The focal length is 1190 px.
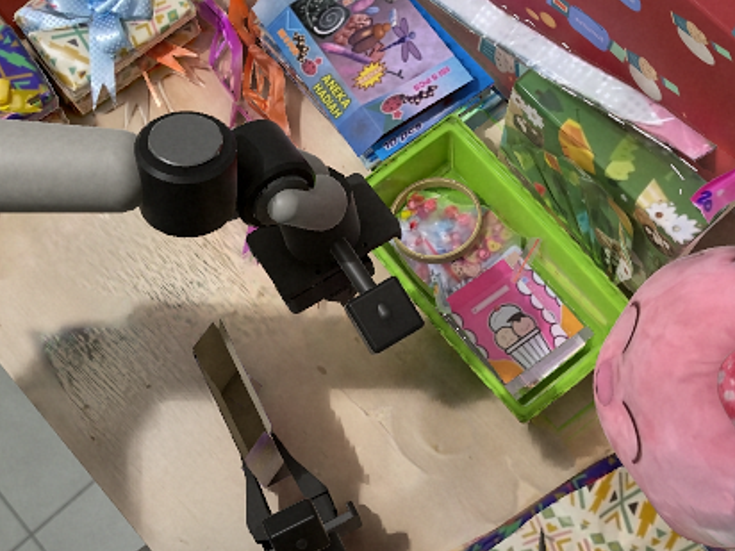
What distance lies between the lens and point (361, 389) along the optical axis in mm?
1118

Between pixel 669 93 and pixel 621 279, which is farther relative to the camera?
pixel 621 279

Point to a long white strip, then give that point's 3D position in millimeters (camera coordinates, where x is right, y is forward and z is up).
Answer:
(694,152), at (254, 946, 96)

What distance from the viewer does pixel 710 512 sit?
0.942 metres

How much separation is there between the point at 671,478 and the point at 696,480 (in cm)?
2.3

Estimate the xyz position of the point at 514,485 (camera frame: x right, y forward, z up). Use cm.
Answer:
(13.3, 108.9, -19.1)

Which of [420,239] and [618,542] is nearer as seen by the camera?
[618,542]

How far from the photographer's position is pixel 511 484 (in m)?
1.090

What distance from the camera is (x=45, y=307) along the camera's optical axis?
3.757 feet

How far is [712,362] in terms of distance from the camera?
901 millimetres

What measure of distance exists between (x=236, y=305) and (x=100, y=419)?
16.8 cm

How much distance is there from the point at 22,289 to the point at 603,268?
1.829 feet

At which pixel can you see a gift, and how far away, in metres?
[63,22], 1.139 metres

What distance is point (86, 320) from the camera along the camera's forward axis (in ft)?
3.743

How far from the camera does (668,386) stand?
919 millimetres

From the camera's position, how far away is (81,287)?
45.31 inches

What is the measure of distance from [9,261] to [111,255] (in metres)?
0.102

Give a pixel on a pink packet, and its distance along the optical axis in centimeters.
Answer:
(537, 279), 112.1 centimeters

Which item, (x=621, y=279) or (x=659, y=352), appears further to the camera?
(x=621, y=279)

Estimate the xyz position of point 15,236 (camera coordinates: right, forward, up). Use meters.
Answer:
(-0.352, 1.168, 0.039)
